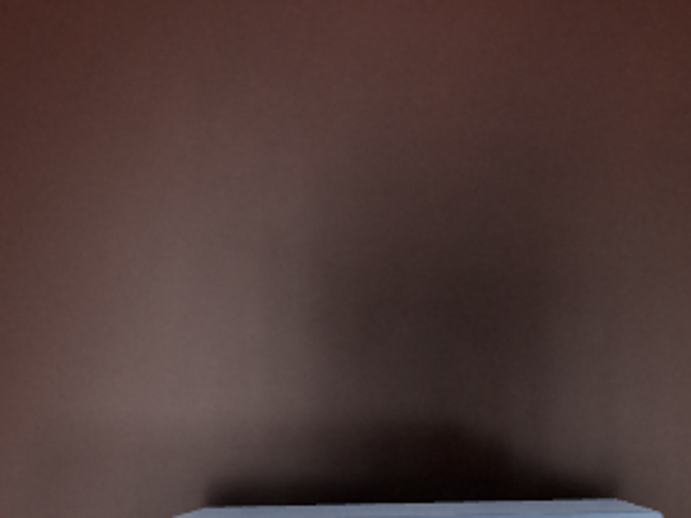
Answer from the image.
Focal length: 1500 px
quick q: the spot at pixel (x=462, y=203) under 16 cm from the cam?
[a] No
[b] Yes
b

What's the camera's distance to the spot at pixel (x=499, y=334)?
[a] 11.6 cm
[b] 5.9 cm
[c] 22.7 cm
a

Range to the spot at pixel (x=625, y=198)?
[a] 24.4 cm
[b] 51.2 cm
[c] 11.7 cm
[d] 5.6 cm
c

Estimate the distance from the camera to the spot at pixel (x=489, y=423).
[a] 46.0 cm
[b] 23.0 cm
[c] 11.5 cm
c

the depth at the spot at pixel (x=677, y=504)?
[a] 24.3 cm
[b] 11.4 cm
[c] 110.0 cm
[d] 51.7 cm
b

